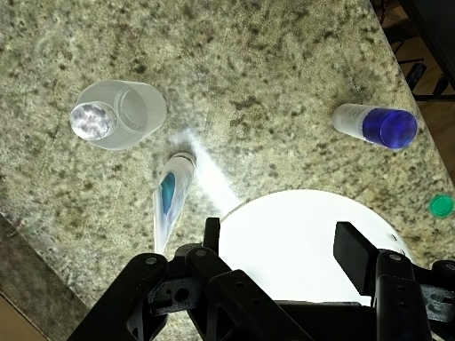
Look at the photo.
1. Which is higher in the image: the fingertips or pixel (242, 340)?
The fingertips are higher in the image.
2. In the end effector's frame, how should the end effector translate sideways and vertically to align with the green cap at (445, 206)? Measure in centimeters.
The in-plane displacement from the gripper axis to the green cap at (445, 206) amounts to 28.8 cm to the right and 7.7 cm down.
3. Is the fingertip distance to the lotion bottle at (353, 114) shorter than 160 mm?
No
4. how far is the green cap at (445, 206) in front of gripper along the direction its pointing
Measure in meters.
0.236 m from the fingertips.
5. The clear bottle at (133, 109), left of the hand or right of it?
From what I can see, left.
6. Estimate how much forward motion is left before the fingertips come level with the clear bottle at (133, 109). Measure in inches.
That'd be 3.9 in.
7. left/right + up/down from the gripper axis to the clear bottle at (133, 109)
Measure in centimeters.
Go 10.6 cm to the left and 6.4 cm up.
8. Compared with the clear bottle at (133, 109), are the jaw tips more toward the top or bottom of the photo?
The jaw tips are nearer the bottom of the photo than the clear bottle at (133, 109).
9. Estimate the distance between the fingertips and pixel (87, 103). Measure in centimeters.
Estimated at 16.1 cm.
